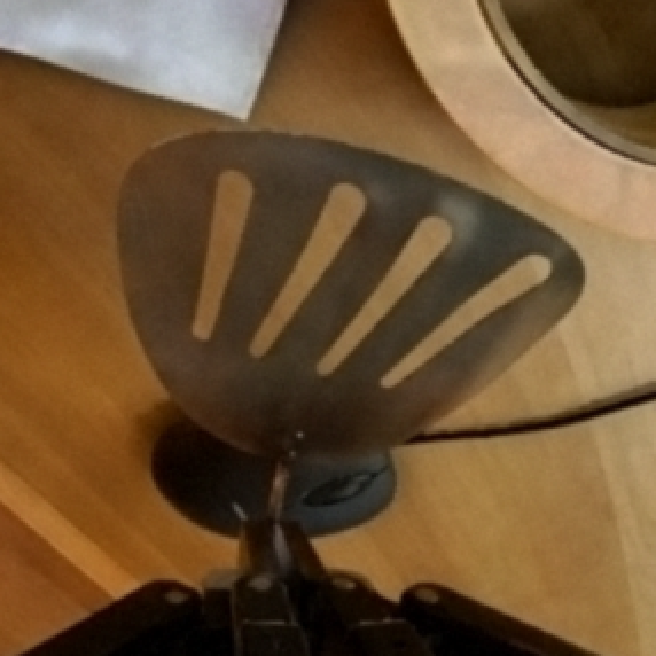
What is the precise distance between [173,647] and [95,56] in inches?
6.31

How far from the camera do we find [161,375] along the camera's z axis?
0.128m

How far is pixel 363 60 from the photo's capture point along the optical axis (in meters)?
0.159

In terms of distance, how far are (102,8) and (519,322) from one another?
13.9 cm

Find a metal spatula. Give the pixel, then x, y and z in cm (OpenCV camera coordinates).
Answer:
(301, 418), at (-0.6, 2.1, 14.0)

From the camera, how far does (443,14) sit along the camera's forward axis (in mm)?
109

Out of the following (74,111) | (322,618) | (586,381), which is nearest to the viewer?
(322,618)

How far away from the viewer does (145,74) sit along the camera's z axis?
16.0 centimetres

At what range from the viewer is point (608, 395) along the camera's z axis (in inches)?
8.05

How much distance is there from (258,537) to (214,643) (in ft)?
0.137

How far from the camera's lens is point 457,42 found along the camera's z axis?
0.366 feet

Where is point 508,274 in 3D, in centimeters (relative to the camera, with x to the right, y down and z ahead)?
(5.8, -1.9, 18.8)

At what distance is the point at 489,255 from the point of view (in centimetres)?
8.4

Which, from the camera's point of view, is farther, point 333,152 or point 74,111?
point 74,111

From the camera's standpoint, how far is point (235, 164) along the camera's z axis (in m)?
0.082

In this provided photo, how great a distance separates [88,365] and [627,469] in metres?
0.227

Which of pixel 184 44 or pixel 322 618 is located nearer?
pixel 322 618

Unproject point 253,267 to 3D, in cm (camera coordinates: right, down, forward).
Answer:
(-1.2, -1.0, 10.1)
